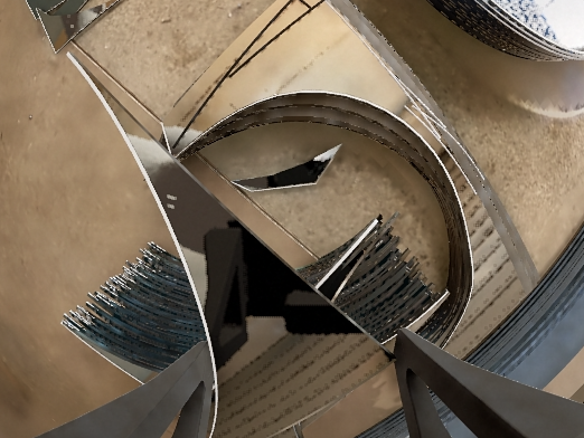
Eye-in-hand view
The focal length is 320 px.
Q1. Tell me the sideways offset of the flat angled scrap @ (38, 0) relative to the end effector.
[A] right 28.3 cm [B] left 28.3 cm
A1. B

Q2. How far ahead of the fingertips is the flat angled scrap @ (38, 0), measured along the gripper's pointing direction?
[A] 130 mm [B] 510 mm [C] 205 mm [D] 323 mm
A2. C

